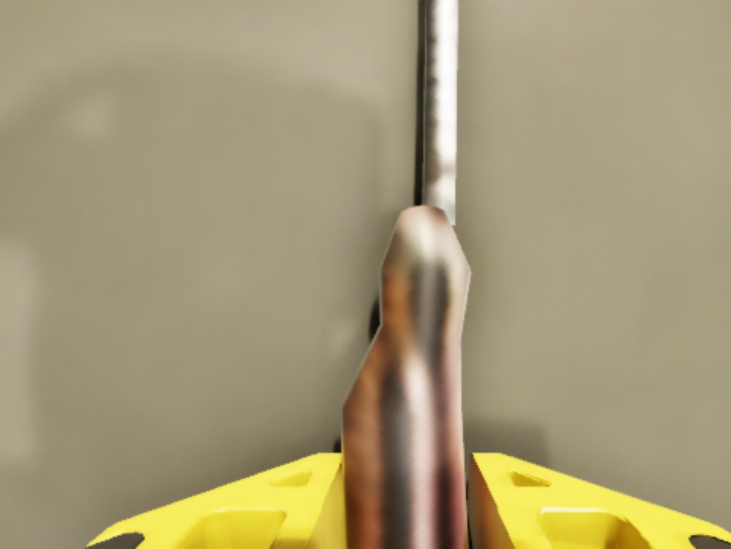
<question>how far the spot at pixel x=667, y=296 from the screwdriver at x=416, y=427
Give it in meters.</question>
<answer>0.055</answer>
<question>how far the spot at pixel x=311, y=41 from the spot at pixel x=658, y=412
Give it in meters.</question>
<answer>0.093</answer>
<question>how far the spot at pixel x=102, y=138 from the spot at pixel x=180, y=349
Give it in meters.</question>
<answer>0.042</answer>
